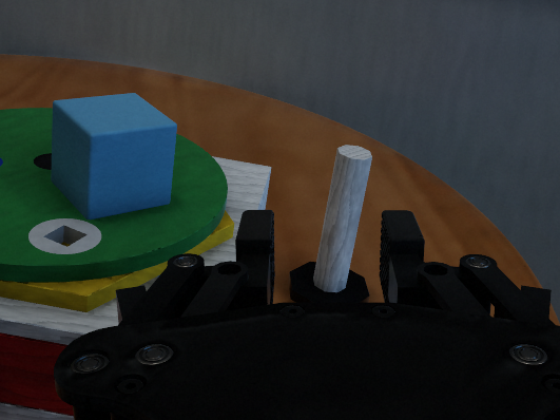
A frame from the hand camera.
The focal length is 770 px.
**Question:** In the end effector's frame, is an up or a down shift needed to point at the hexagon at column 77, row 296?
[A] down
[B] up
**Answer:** [A] down

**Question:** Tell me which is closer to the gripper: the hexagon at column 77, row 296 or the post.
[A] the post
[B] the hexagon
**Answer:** [B] the hexagon

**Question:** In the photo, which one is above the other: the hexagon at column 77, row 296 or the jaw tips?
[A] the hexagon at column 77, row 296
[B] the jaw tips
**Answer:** [B] the jaw tips

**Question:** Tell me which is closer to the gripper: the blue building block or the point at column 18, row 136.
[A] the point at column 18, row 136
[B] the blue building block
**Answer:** [B] the blue building block

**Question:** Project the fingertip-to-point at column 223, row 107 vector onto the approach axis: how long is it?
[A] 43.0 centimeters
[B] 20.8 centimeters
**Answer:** [A] 43.0 centimeters

